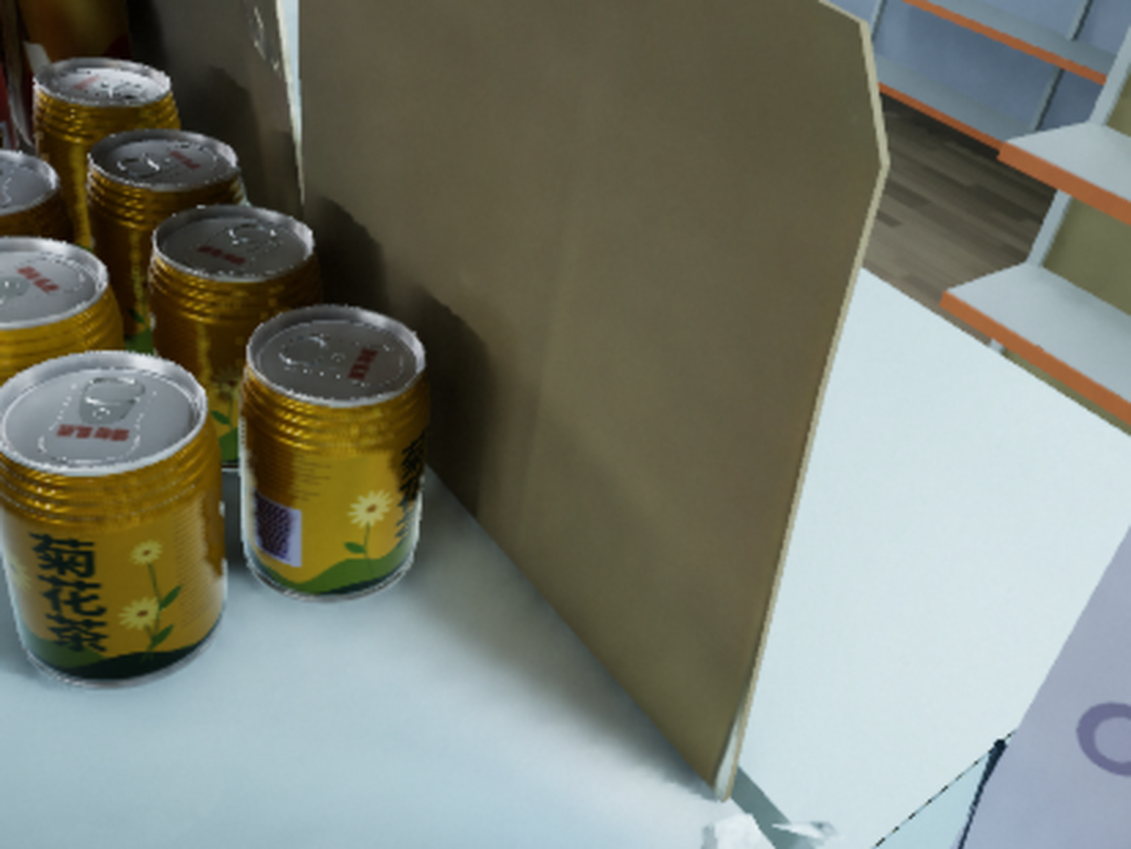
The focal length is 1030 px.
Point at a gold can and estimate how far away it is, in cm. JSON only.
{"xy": [94, 510], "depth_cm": 28.7}
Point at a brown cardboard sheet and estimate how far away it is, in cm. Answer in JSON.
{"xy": [560, 253], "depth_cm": 33.2}
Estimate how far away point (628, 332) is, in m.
0.315
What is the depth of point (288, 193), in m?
0.545
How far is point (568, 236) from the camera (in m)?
0.326
